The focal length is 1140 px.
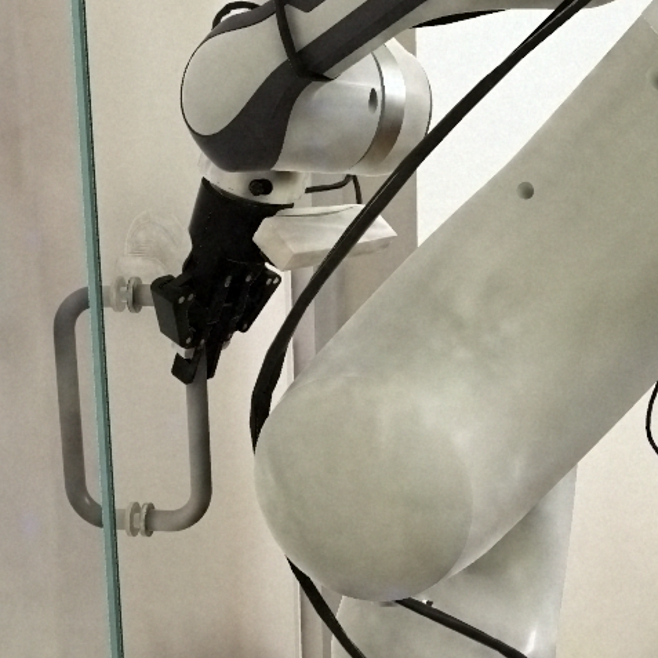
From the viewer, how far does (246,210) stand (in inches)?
34.31

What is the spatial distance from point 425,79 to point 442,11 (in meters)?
0.148

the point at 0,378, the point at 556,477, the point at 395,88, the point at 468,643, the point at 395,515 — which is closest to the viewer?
the point at 395,515

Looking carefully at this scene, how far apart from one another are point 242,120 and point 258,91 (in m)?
0.022

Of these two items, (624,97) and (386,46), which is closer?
(624,97)

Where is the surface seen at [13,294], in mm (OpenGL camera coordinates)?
(-581, 63, -2080)

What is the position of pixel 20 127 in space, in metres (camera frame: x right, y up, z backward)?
(-0.561, 0.365, -2.045)

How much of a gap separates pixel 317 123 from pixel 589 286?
323mm

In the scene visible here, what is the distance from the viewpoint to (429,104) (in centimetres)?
78.7

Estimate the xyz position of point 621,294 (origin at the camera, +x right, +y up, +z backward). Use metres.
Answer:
(0.113, 0.013, -0.446)

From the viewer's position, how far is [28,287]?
2103mm

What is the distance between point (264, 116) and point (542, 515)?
0.982 feet

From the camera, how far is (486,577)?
558mm

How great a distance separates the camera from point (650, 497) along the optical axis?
2.149m

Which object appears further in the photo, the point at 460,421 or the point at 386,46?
the point at 386,46

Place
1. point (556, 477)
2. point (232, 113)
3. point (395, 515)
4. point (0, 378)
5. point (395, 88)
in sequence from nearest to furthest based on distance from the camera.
point (395, 515), point (556, 477), point (232, 113), point (395, 88), point (0, 378)

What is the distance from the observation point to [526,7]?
2.113 feet

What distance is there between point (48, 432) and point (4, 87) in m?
0.650

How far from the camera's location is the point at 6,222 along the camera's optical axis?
2050 mm

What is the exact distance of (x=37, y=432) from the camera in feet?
7.092

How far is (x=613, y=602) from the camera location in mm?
2084

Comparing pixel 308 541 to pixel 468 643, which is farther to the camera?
pixel 468 643

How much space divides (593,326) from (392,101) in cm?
35.4
